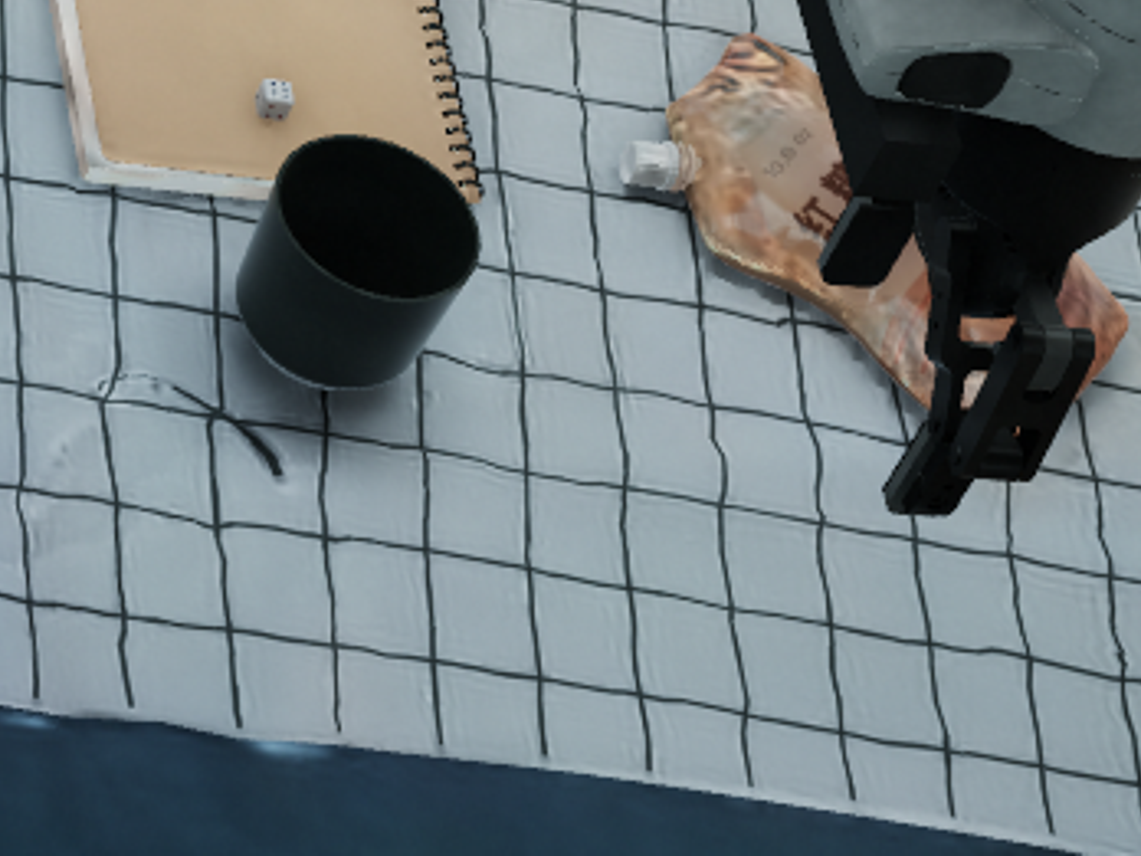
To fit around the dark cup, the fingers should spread 0.07 m.
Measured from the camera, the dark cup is 2.59 m away.
